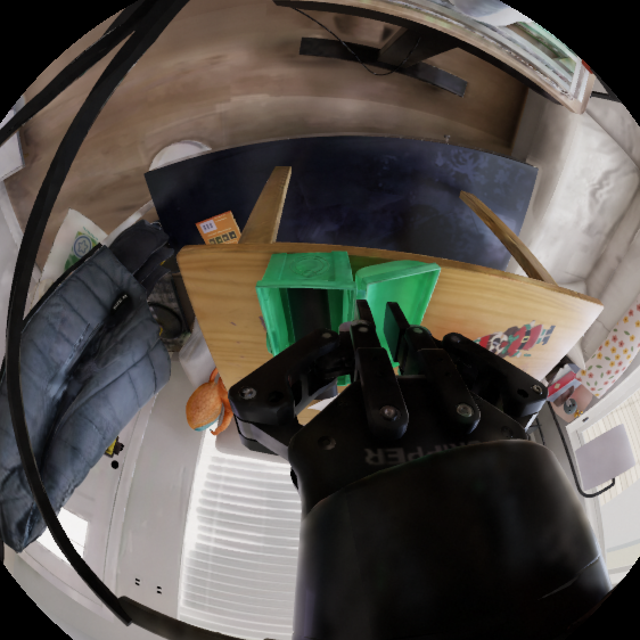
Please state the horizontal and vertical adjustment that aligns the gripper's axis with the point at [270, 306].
left: 7.9 cm, down: 1.8 cm

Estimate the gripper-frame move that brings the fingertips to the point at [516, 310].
right: 21.3 cm, down: 3.5 cm, forward: 10.8 cm

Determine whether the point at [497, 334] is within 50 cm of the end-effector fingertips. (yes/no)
yes

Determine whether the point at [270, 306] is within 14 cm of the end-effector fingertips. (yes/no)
yes

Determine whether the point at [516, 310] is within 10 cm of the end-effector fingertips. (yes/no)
no

